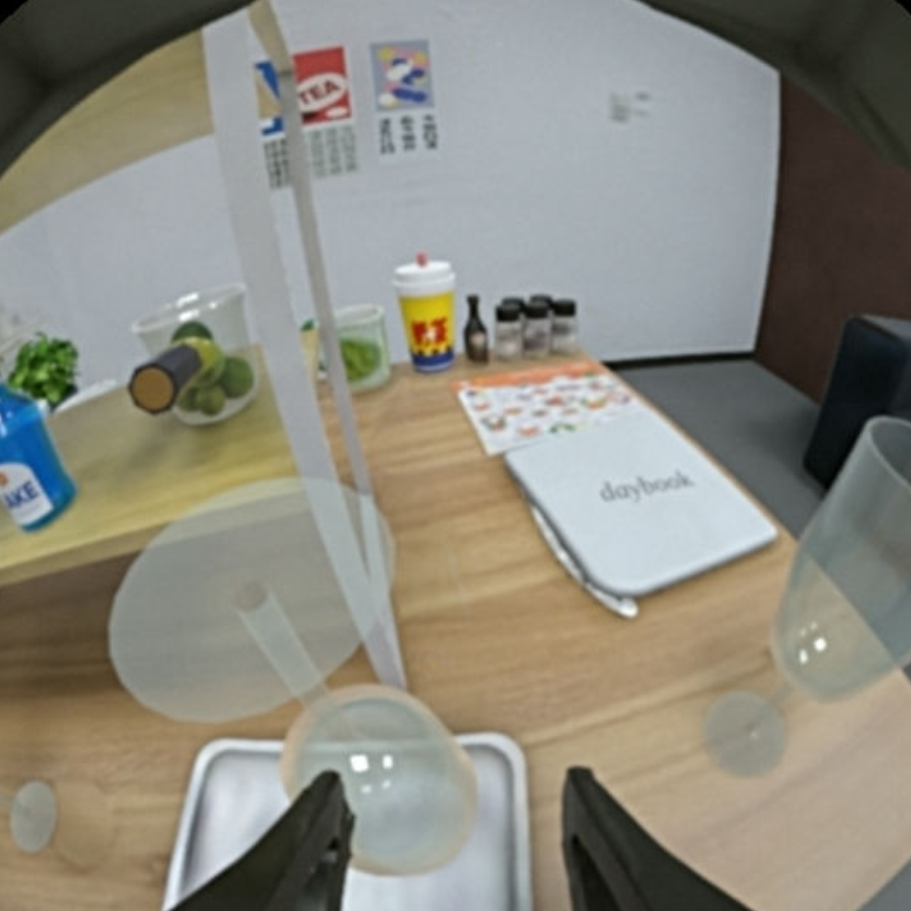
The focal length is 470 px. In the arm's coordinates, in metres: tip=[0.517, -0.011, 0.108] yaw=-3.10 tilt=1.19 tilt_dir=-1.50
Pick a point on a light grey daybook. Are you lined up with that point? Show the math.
Light grey daybook: at (663, 512)
Where the gripper would land if lowered vertically: (480, 864)
Error right in the image ≈ 0.167 m
Error up in the image ≈ 0.247 m
Image right, in the arm's axes = (cos(yaw), sin(yaw)) = (cos(-3.10), sin(-3.10)) = (-0.999, -0.042)
Image up, in the arm's axes = (-sin(yaw), cos(yaw)) = (0.042, -0.999)
Move = error right · image right + error up · image up = 0.167 · (-0.999, -0.042) + 0.247 · (0.042, -0.999) = (-0.156, -0.254) m
Goal = tip + move = (0.517, -0.011) + (-0.156, -0.254) = (0.361, -0.265) m
Length of the move = √((-0.156)² + (-0.254)²) = 0.298 m
Lined up (within 0.02 m)? 0.298 ≥ 0.02, so no
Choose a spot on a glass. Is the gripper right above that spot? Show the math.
Glass: at (826, 642)
Where the gripper would land if lowered vertically: (480, 864)
Error right in the image ≈ 0.135 m
Error up in the image ≈ 0.037 m
Image right, in the arm's axes = (cos(yaw), sin(yaw)) = (cos(-3.10), sin(-3.10)) = (-0.999, -0.042)
Image up, in the arm's axes = (-sin(yaw), cos(yaw)) = (0.042, -0.999)
Move = error right · image right + error up · image up = 0.135 · (-0.999, -0.042) + 0.037 · (0.042, -0.999) = (-0.133, -0.043) m
Goal = tip + move = (0.517, -0.011) + (-0.133, -0.043) = (0.384, -0.054) m
Length of the move = √((-0.133)² + (-0.043)²) = 0.140 m
Lined up (within 0.02 m)? 0.140 ≥ 0.02, so no
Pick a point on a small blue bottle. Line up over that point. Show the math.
Small blue bottle: at (21, 443)
Where the gripper would land if lowered vertically: (480, 864)
Error right in the image ≈ -0.185 m
Error up in the image ≈ 0.103 m
Image right, in the arm's axes = (cos(yaw), sin(yaw)) = (cos(-3.10), sin(-3.10)) = (-0.999, -0.042)
Image up, in the arm's axes = (-sin(yaw), cos(yaw)) = (0.042, -0.999)
Move = error right · image right + error up · image up = -0.185 · (-0.999, -0.042) + 0.103 · (0.042, -0.999) = (0.189, -0.095) m
Goal = tip + move = (0.517, -0.011) + (0.189, -0.095) = (0.706, -0.106) m
Length of the move = √(0.189² + (-0.095)²) = 0.212 m
Lined up to begin with (within 0.02 m)? 0.212 ≥ 0.02, so no
